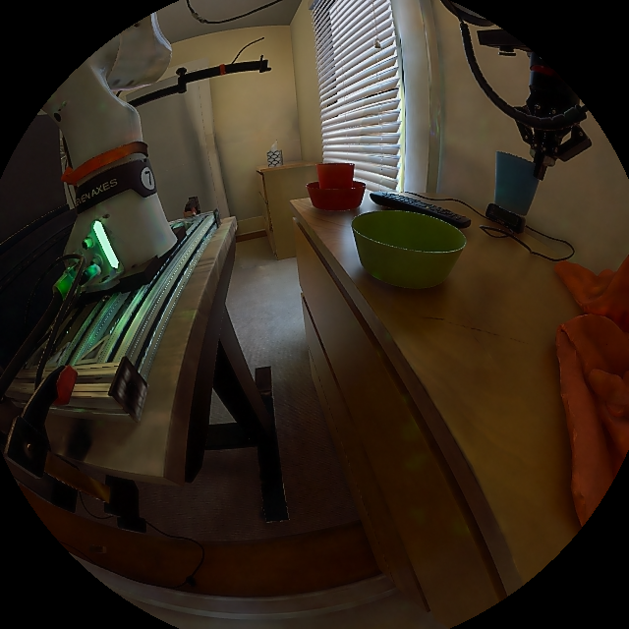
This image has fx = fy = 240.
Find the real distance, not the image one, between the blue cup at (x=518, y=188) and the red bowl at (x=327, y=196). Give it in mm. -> 313 millimetres.
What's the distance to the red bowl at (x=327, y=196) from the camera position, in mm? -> 382 millimetres.
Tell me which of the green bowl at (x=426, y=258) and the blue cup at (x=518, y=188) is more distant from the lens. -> The blue cup.
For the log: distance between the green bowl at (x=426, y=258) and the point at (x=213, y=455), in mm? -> 968 millimetres.
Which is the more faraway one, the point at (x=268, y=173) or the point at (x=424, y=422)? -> The point at (x=268, y=173).
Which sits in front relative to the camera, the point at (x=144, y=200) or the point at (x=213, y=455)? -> The point at (x=144, y=200).
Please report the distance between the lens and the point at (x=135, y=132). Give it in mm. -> 174 millimetres.
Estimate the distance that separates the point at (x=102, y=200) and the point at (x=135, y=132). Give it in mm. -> 100 millimetres.
